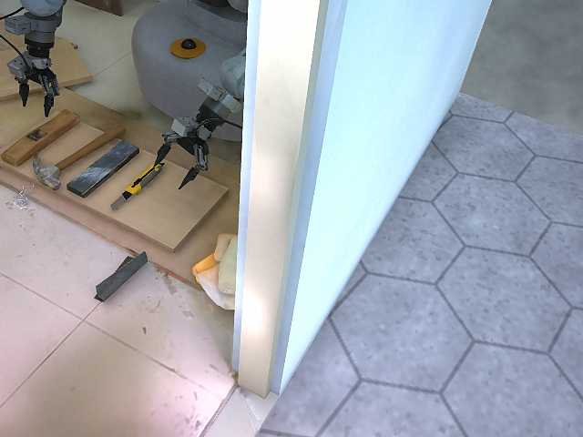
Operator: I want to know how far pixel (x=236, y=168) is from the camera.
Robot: 1.65 m
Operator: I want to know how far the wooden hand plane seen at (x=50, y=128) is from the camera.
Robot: 1.62 m
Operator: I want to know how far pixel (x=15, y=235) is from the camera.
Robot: 1.42 m
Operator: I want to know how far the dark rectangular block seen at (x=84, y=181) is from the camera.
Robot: 1.50 m
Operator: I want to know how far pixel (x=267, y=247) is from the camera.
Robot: 0.87 m
